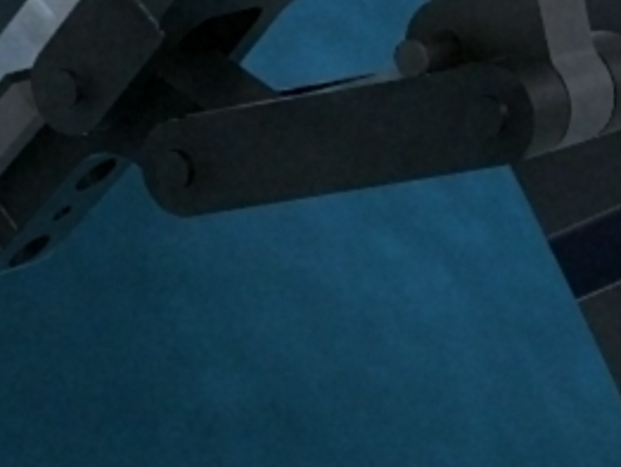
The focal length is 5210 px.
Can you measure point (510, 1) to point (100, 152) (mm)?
As the crow flies, point (510, 1) to point (100, 152) is 65 millimeters.

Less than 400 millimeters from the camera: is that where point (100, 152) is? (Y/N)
N

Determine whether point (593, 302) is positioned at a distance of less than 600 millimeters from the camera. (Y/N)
N

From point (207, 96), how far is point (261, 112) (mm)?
Straight-line distance, point (207, 96) to point (261, 112): 17 millimeters.

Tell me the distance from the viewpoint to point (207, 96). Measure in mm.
Point (207, 96) appears at a camera distance of 636 millimeters.

